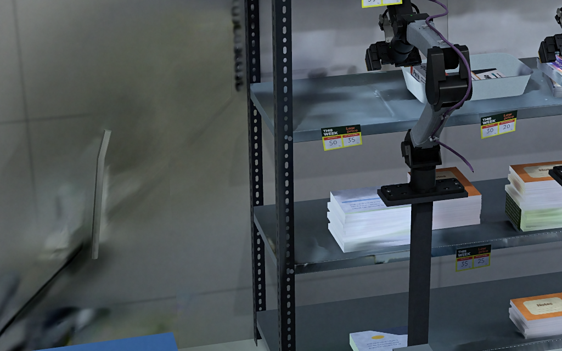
Judge whether the crayon case @ column 556, row 89 lies more than 2 m away from the camera.
Answer:
yes
Please report the distance between the lens and the spot at column 523, row 110. [m] Round it. Digits only.
Answer:
3.2
What's the range from the camera to the spot at column 448, row 176 (m)? Round it. Digits only.
Answer:
3.5
Can you tell how far the spot at column 439, row 188 is from the camera (m)? Round it. Digits only.
Answer:
3.0
The crayon case @ column 556, row 89 and the spot at column 412, row 117: distance (m)? Round it. Digits only.
Answer:
0.4
Estimate depth: the spot at column 412, row 117. [m] Round it. Digits only.
Answer:
3.1
